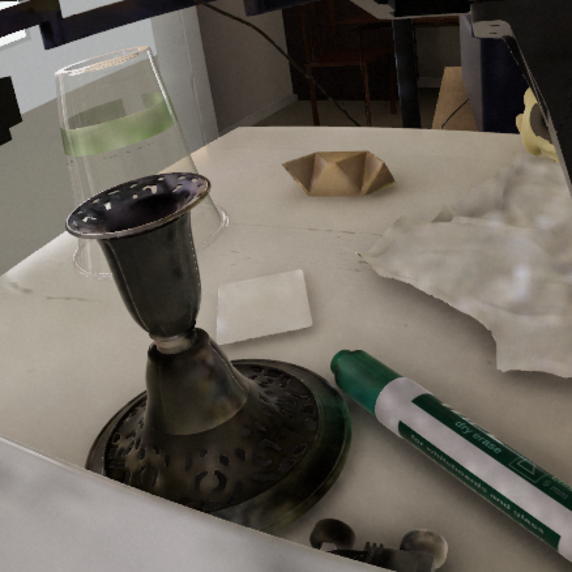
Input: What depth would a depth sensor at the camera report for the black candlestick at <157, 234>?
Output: 6.6 inches
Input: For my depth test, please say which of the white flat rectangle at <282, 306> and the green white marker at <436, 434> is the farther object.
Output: the white flat rectangle
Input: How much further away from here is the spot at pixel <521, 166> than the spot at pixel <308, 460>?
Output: 6.5 inches
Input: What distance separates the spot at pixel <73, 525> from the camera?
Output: 3.9 inches
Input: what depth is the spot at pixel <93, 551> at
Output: 3.6 inches
